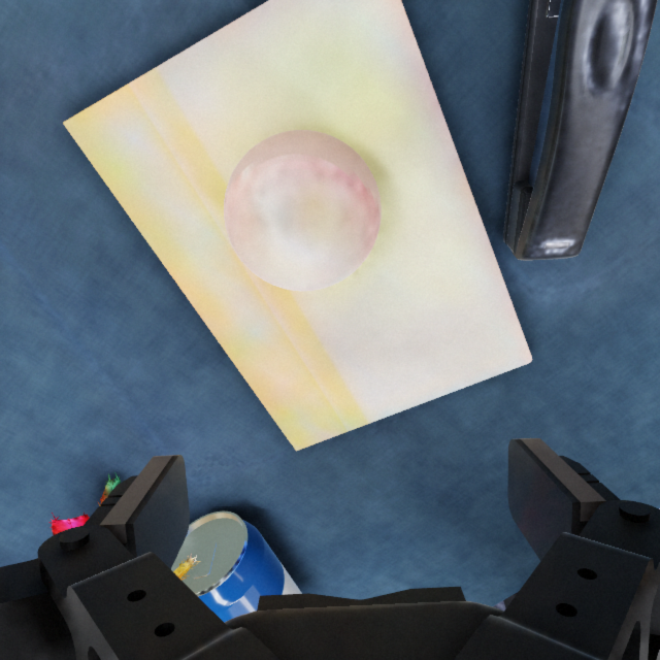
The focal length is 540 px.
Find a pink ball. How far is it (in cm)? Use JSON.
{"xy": [315, 179], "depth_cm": 19.0}
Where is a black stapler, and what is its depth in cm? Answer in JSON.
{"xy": [596, 90], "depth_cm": 18.9}
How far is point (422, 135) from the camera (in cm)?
23.5
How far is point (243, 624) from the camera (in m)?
0.076
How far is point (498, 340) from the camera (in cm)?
28.9
